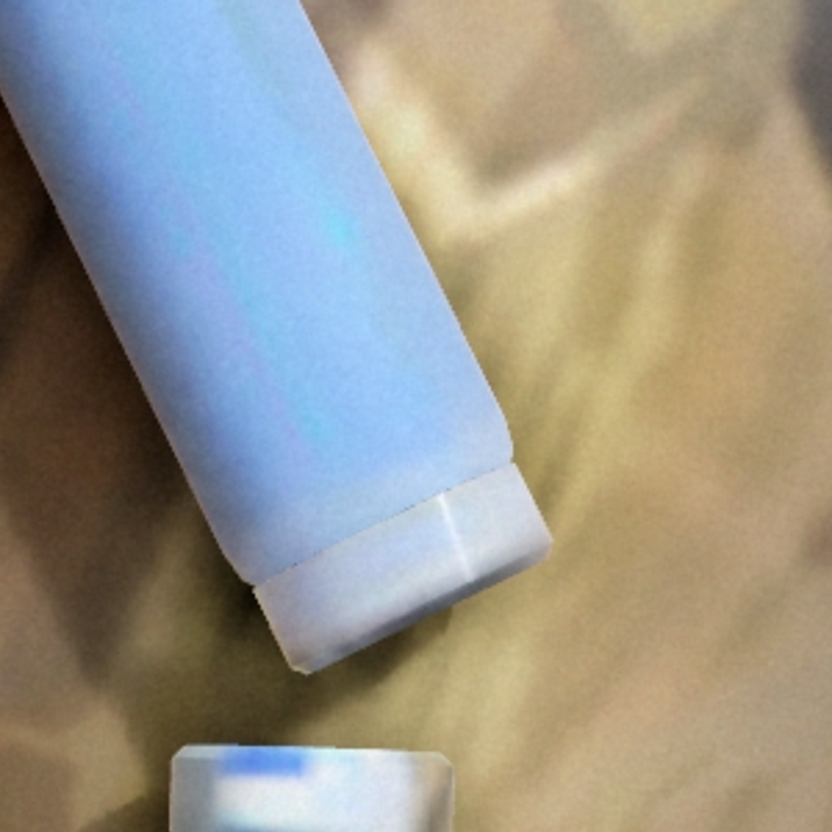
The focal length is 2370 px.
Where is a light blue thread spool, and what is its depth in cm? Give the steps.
Position in the image: (267, 334)
Edges: (122, 343), (401, 208)
Apparent size = sqrt((401 - 122)^2 + (343 - 208)^2) = 310 px
Actual size: about 1.6 cm
Distance = focal length * actual size / apparent size = 2370 * 1.6 / 310 = 12.2 cm
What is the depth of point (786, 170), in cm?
14.0
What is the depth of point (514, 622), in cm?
13.7
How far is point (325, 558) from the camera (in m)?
0.122
